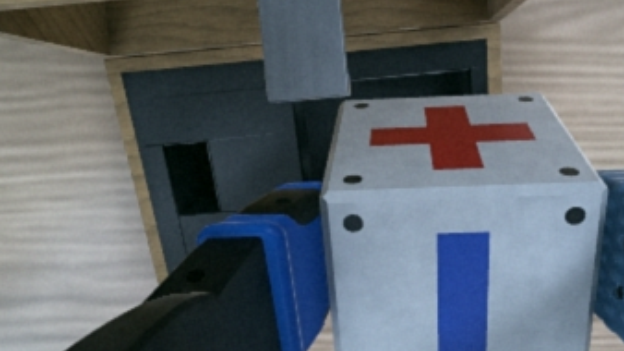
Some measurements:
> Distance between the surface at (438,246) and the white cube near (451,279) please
0.7 centimeters
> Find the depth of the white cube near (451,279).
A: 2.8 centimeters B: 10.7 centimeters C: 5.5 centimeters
B
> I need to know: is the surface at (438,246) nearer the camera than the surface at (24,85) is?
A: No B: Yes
B
